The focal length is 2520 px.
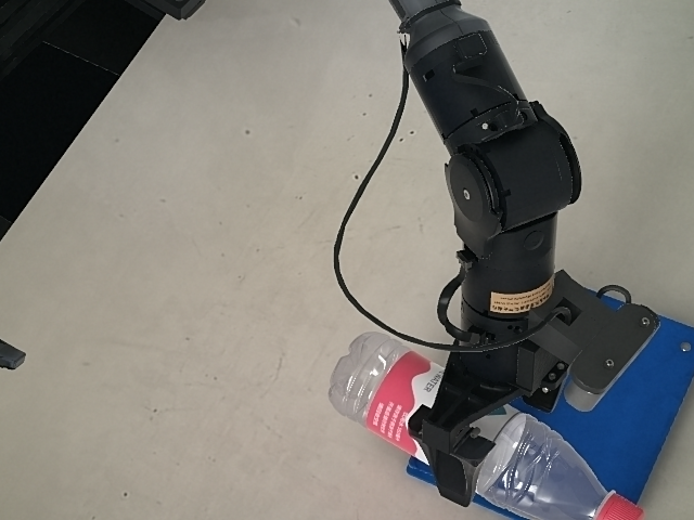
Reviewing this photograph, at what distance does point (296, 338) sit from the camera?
5.777ft

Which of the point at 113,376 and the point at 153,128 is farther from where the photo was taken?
the point at 153,128

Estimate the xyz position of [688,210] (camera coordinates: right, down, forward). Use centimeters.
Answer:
(25.1, -3.6, 185.3)

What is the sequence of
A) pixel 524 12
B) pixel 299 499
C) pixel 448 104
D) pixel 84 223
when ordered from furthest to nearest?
pixel 524 12 > pixel 84 223 > pixel 299 499 > pixel 448 104

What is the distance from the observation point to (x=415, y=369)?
166.6 centimetres

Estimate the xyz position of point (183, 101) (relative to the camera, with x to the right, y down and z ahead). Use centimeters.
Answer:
(-12.1, -11.8, 187.4)

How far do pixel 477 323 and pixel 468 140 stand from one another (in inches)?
5.06

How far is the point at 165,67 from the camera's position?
1.89 m

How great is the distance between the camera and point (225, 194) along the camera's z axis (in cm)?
182.8

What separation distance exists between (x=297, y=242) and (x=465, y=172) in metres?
0.34

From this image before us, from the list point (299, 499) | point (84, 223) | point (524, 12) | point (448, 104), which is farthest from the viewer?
point (524, 12)

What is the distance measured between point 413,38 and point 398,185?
341 mm

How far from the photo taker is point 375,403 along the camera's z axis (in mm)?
1664

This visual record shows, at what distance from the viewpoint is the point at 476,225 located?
149.7 cm

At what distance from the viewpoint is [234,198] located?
1826 millimetres

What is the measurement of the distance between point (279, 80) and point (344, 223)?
36.0cm

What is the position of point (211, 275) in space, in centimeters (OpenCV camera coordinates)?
(-9.6, 1.1, 178.6)

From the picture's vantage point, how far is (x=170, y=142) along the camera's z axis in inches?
72.87

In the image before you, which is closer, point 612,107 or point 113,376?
point 113,376

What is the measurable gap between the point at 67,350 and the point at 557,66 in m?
0.45

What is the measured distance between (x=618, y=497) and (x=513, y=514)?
8.7cm

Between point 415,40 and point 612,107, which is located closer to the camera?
point 415,40

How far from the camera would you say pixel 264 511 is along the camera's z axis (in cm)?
168.0
